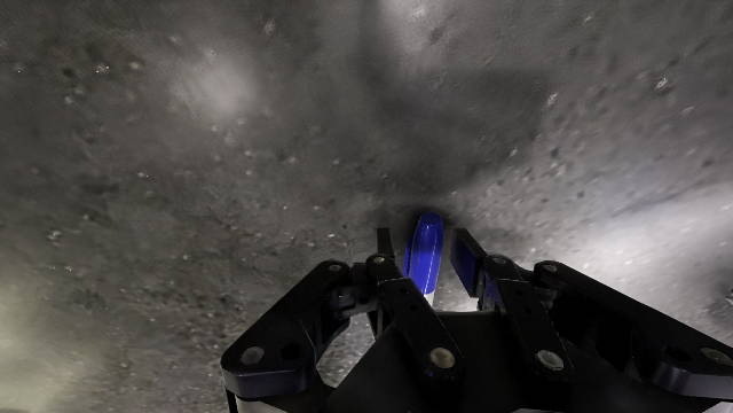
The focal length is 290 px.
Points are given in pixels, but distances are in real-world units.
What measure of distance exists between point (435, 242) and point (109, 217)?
0.189 metres

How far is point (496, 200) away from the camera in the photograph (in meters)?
0.165

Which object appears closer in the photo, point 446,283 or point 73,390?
point 446,283

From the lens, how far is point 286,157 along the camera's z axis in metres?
0.152

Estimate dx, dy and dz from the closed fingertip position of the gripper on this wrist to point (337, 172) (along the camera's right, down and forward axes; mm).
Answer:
(-47, -39, -14)

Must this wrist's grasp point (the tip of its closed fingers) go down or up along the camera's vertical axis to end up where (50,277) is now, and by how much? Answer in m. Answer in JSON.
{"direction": "down", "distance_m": 0.026}

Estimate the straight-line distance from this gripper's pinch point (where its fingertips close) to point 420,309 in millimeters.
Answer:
87

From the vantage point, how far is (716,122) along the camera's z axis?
0.470 feet

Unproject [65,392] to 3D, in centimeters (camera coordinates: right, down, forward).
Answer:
(-27.6, 17.1, 26.8)

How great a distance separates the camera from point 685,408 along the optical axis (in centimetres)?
7.1

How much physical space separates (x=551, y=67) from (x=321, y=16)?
0.340ft

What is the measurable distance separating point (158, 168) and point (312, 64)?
0.327ft

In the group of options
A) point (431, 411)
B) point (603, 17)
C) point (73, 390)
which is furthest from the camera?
point (73, 390)

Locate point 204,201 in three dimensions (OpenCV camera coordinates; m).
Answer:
(-0.092, -0.003, 0.166)

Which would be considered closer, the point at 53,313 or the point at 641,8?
the point at 641,8

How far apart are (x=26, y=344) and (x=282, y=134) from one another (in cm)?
28.4

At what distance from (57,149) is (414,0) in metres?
0.189

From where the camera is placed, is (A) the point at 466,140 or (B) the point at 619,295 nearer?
(B) the point at 619,295

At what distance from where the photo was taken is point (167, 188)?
16.2cm

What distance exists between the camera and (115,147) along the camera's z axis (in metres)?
0.150

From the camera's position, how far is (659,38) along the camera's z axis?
0.125m

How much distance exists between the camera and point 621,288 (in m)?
0.201

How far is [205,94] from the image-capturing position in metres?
0.137

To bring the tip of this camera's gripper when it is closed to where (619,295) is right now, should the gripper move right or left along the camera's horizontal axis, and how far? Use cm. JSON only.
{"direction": "right", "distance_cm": 5.6}

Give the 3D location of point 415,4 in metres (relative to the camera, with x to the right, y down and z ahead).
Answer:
(0.020, -0.082, 0.119)

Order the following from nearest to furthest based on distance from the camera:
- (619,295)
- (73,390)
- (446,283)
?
(619,295), (446,283), (73,390)

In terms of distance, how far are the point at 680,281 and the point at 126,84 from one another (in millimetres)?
346
